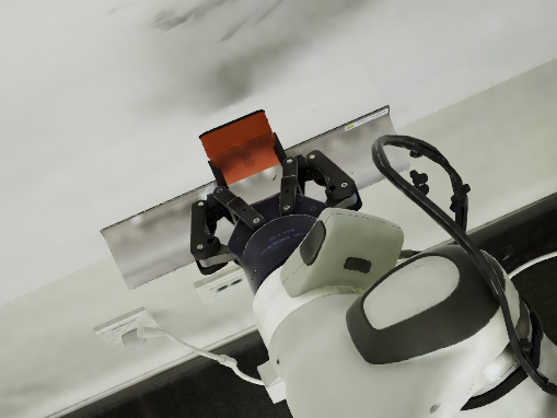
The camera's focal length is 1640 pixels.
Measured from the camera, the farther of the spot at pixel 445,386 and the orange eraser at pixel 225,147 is the orange eraser at pixel 225,147.
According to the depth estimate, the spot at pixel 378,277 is 1.18 metres from the camera.
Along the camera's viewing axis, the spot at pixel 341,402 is 1.09 metres out.
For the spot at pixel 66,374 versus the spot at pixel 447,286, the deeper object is the spot at pixel 66,374.
